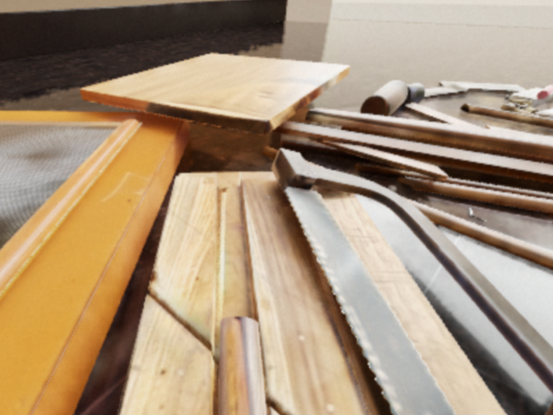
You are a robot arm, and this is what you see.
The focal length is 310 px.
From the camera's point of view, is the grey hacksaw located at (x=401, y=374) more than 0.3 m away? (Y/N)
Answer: N.
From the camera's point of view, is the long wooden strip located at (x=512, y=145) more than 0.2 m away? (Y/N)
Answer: Y.
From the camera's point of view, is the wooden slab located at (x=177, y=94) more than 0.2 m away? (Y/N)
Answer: Y.
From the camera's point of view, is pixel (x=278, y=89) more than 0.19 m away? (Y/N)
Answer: Y.
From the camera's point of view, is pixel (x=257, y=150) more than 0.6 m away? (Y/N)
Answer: N.
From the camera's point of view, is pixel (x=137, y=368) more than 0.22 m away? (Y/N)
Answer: N.
